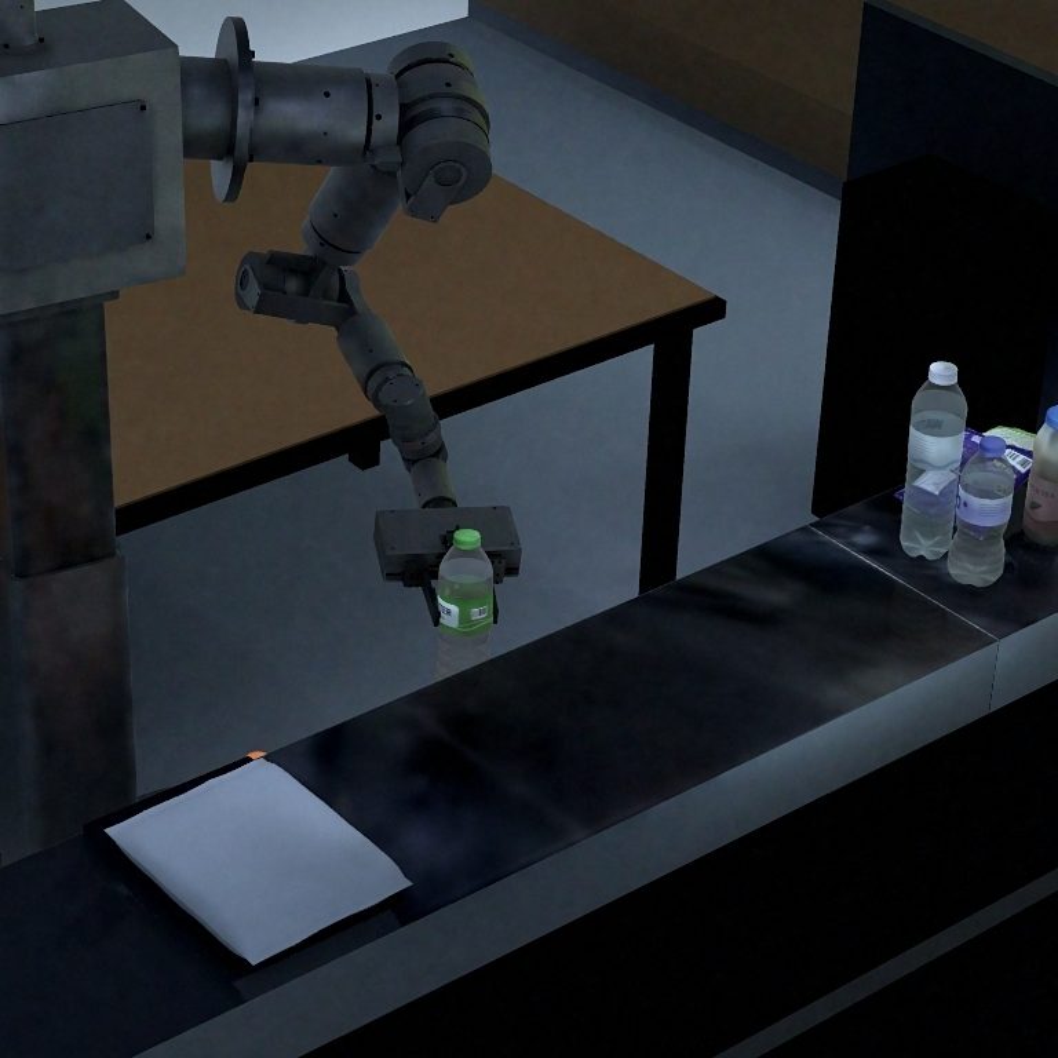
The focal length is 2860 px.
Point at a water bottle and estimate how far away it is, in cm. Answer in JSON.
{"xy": [937, 419], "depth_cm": 323.8}
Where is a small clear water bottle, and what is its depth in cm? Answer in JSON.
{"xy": [978, 482], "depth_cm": 322.4}
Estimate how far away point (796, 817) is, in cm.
310.8
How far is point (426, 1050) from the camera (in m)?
2.863
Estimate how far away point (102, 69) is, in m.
3.190
